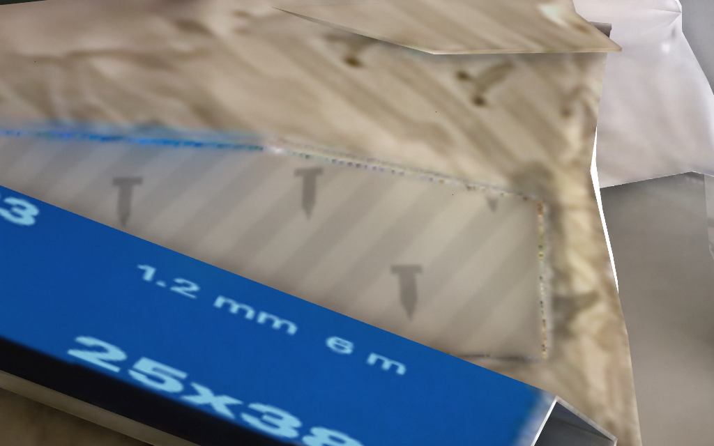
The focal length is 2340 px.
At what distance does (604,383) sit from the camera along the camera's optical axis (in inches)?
22.13

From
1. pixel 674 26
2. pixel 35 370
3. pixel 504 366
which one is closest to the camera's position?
pixel 35 370

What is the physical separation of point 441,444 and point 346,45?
11.3cm

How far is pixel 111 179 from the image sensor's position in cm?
56.4

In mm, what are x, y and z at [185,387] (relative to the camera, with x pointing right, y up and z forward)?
(-38, -37, 522)

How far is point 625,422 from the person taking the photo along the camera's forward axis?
560 millimetres

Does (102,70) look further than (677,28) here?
No

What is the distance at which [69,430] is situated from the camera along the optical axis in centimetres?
54.9

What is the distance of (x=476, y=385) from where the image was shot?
0.52 meters

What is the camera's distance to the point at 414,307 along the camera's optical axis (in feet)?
1.83

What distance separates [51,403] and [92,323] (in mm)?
29

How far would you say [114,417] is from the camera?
526mm

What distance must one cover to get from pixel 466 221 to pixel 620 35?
0.518 feet

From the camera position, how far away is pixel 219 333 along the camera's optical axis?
0.52 meters

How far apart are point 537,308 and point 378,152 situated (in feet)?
0.18

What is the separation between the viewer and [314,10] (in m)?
0.58

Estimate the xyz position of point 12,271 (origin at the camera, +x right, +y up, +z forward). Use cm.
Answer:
(-7.7, -1.1, 52.7)

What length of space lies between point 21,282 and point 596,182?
5.93 inches

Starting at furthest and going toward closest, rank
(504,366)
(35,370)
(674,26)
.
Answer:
(674,26)
(504,366)
(35,370)

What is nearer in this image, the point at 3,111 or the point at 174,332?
the point at 174,332

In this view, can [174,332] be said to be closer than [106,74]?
Yes

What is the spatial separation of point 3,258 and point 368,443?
0.09m

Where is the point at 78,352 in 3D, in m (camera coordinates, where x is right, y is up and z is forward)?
(-0.062, -0.029, 0.523)
